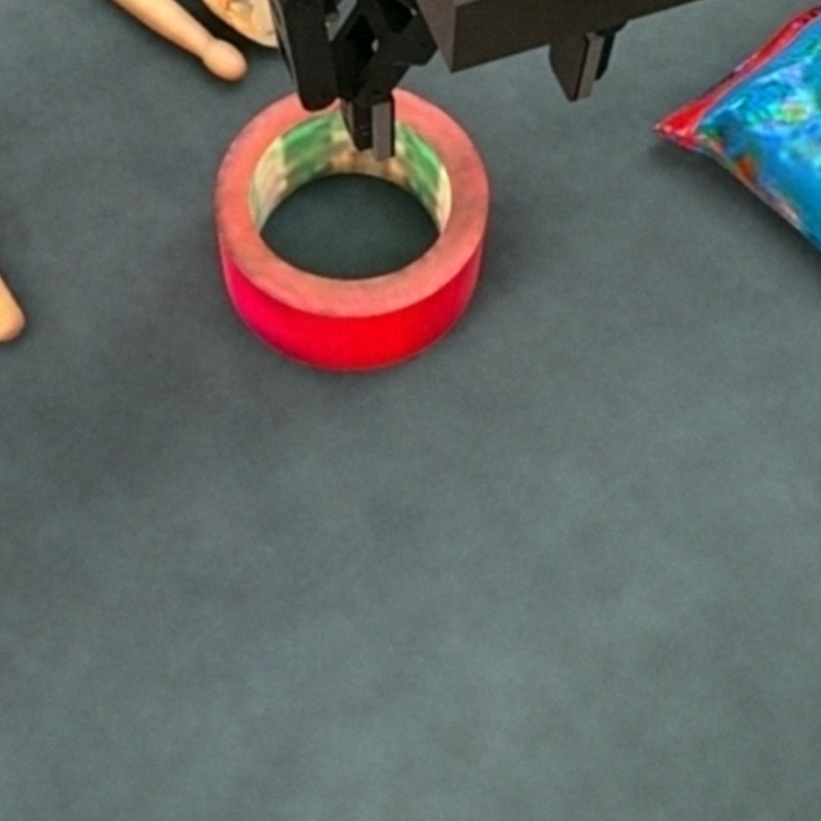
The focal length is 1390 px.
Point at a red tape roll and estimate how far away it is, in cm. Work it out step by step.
Position in the image: (289, 159)
Edges: (219, 236), (485, 223)
Size in the image = √((485 − 219)² + (236 − 223)²) = 266 px
Actual size ≈ 9.7 cm
Depth = focal length × actual size ÷ size in the image = 1390 × 9.7 ÷ 266 = 50.7 cm
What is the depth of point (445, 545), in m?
0.495
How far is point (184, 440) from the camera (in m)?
0.517
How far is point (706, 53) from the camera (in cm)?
59.8
